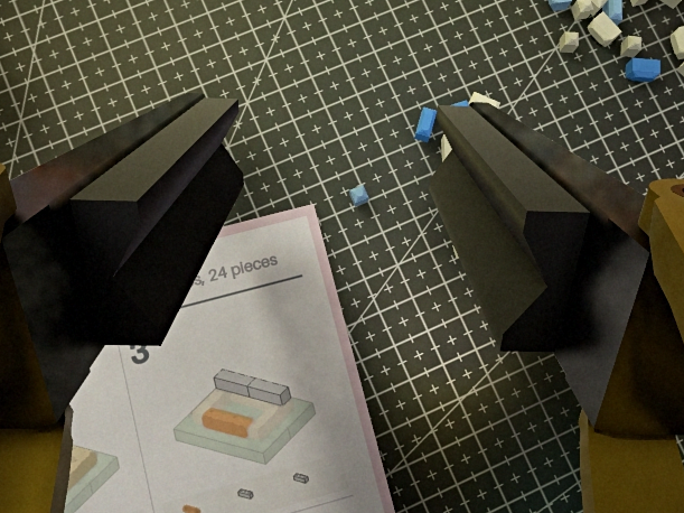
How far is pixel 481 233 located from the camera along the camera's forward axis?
0.296ft

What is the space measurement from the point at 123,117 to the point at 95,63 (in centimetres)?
1.8

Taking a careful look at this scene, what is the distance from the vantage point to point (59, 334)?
2.35 inches

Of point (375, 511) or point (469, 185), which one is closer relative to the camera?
point (469, 185)

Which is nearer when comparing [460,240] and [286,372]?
[460,240]

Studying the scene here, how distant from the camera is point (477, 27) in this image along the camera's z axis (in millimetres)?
160

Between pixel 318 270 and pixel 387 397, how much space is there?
0.039m

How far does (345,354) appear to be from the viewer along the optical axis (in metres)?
0.142

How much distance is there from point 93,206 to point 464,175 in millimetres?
74

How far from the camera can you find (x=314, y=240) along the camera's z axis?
147mm

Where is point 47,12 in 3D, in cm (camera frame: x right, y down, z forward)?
(-8.5, -7.0, 16.0)

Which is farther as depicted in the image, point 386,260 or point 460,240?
point 386,260

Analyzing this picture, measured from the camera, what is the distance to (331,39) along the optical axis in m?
0.159

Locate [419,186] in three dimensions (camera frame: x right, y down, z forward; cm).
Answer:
(2.2, -2.0, 15.2)

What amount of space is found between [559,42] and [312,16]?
0.241 feet

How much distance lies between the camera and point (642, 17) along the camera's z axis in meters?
0.161

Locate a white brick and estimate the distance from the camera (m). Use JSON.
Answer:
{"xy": [683, 36], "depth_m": 0.156}

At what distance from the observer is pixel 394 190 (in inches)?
5.98
